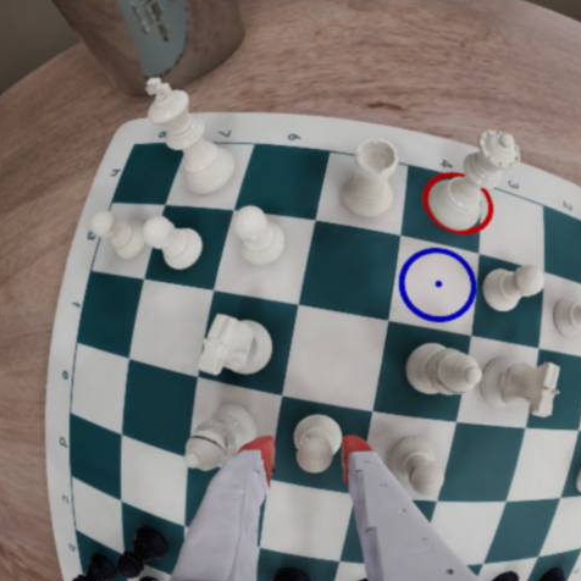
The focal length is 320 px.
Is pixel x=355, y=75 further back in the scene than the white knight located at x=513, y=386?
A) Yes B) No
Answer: A
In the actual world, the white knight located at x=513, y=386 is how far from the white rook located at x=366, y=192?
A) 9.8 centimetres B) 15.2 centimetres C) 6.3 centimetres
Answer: A
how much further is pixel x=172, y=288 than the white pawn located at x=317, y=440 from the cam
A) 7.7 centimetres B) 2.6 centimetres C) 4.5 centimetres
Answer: C
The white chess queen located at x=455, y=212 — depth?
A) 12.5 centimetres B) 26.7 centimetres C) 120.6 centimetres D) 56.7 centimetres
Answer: A
